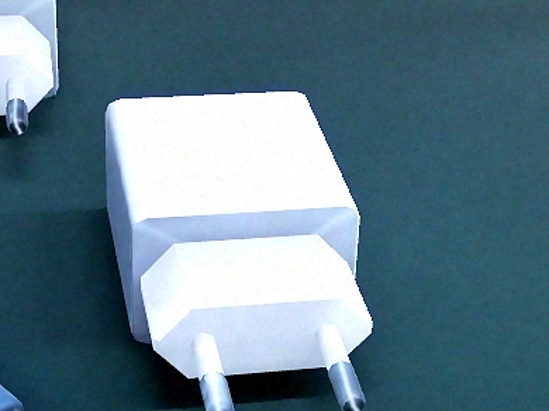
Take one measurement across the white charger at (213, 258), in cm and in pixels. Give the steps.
Physical span ≈ 4.0 cm
Opposite edges: (118, 267), (357, 246)
Span in the image = √((357 − 118)² + (267 − 246)²) = 240 px
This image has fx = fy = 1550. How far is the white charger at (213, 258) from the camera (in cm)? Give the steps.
Depth = focal length × physical span ÷ span in the image = 1550 × 4.0 ÷ 240 = 25.8 cm
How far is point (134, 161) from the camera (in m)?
0.259
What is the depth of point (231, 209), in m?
0.247
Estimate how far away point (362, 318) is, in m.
0.240
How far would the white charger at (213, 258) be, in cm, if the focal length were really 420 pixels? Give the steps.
Depth = focal length × physical span ÷ span in the image = 420 × 4.0 ÷ 240 = 7.0 cm
